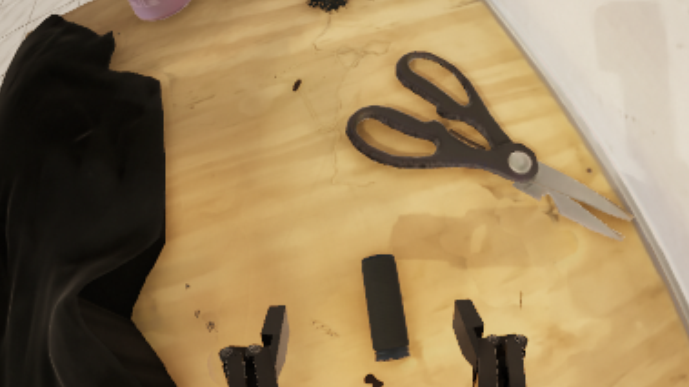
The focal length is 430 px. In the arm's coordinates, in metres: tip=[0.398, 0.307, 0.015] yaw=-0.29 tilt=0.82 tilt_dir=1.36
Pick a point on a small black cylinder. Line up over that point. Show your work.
Small black cylinder: at (382, 282)
Where the gripper would land: (374, 332)
Offset right in the image: about 0.006 m
Offset up in the image: about 0.027 m
Image right, in the arm's axes = (cos(yaw), sin(yaw)) = (cos(-0.29), sin(-0.29)) = (0.958, -0.286)
Image up, in the arm's axes = (-sin(yaw), cos(yaw)) = (0.286, 0.958)
Move = offset right * image right + offset up * image up = 0.006 * (0.958, -0.286) + 0.027 * (0.286, 0.958) = (0.013, 0.024) m
New position = tip + move = (0.398, 0.307) + (0.013, 0.024) = (0.411, 0.331) m
Length of the move = sqrt(0.013^2 + 0.024^2) = 0.027 m
Lined up to begin with (within 0.02 m)? 0.027 >= 0.02, so no
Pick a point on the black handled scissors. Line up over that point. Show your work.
Black handled scissors: at (544, 178)
Where the gripper would land: (374, 332)
Offset right in the image: about 0.118 m
Offset up in the image: about 0.091 m
Image right, in the arm's axes = (cos(yaw), sin(yaw)) = (cos(-0.29), sin(-0.29)) = (0.958, -0.286)
Image up, in the arm's axes = (-sin(yaw), cos(yaw)) = (0.286, 0.958)
Move = offset right * image right + offset up * image up = 0.118 * (0.958, -0.286) + 0.091 * (0.286, 0.958) = (0.139, 0.053) m
New position = tip + move = (0.398, 0.307) + (0.139, 0.053) = (0.537, 0.360) m
Length of the move = sqrt(0.139^2 + 0.053^2) = 0.149 m
Lined up to begin with (within 0.02 m)? 0.149 >= 0.02, so no
